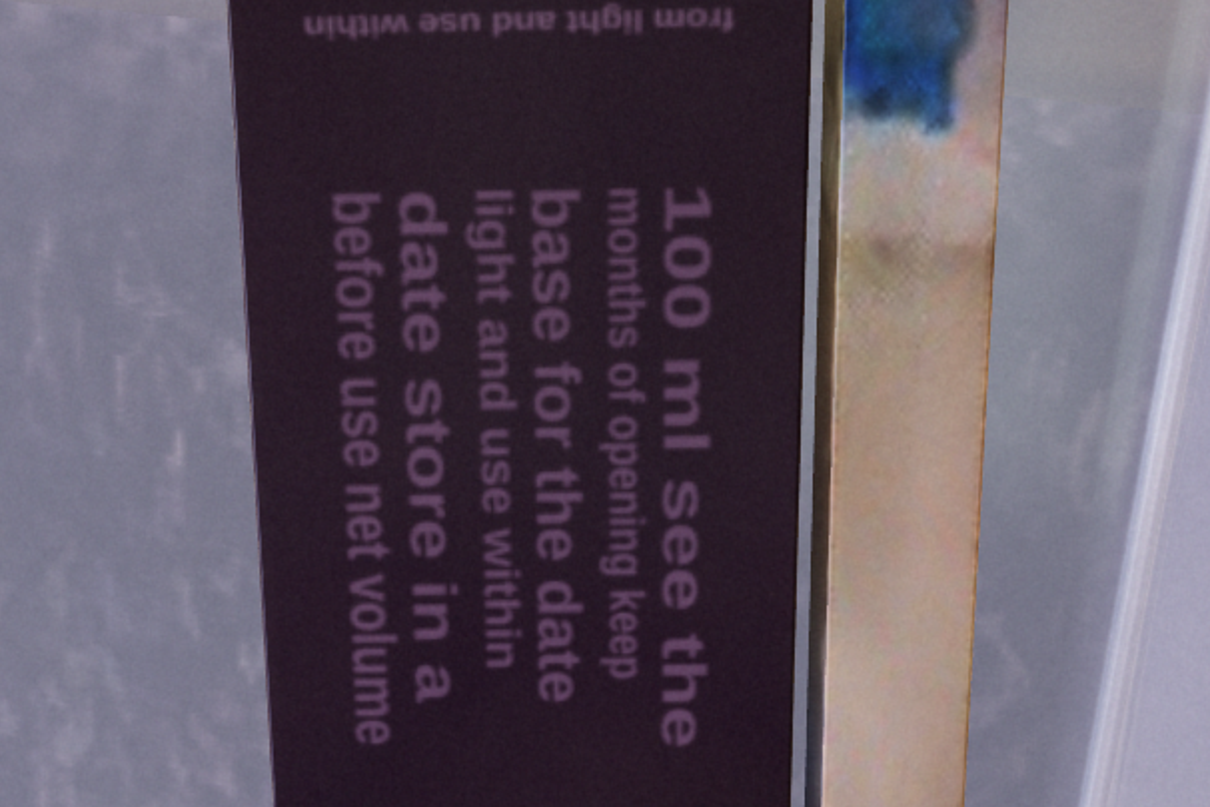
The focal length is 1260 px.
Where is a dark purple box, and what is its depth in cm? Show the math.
Location: (540, 190)
Endpoints: (257, 559), (798, 548)
Size in pixels = √((798 - 257)² + (559 - 548)²) = 541 px
True size ≈ 6.4 cm
Distance from the camera = focal length × true size / size in pixels = 1260 × 6.4 / 541 = 14.9 cm
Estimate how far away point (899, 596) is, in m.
0.150
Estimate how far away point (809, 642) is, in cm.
16.2
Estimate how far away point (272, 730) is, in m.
0.153
